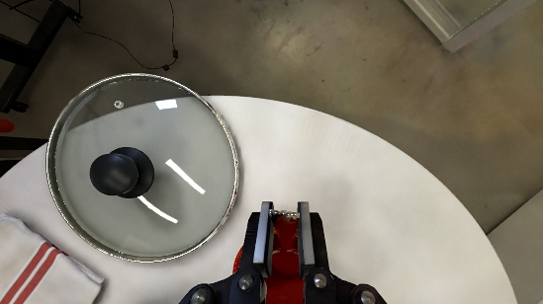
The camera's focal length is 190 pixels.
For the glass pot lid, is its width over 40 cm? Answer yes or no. no
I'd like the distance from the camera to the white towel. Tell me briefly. It's 25.0 cm away.
